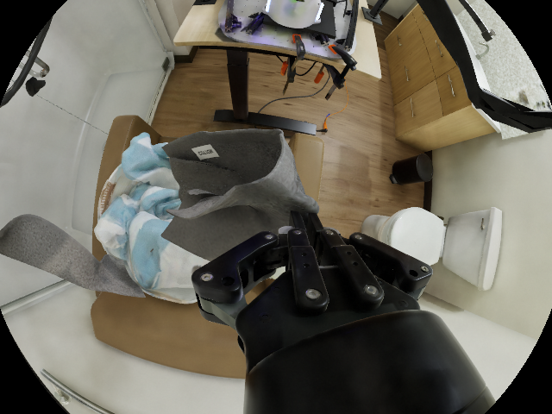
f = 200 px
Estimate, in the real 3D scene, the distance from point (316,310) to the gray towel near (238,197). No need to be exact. 12 centimeters
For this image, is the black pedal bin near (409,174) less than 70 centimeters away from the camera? no
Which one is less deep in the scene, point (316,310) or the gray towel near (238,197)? point (316,310)
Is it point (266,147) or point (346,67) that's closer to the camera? point (266,147)
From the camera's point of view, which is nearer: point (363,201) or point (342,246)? point (342,246)
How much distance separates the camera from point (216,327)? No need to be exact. 46 centimeters
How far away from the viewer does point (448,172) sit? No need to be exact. 119 centimeters
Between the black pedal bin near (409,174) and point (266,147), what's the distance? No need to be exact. 140 centimeters
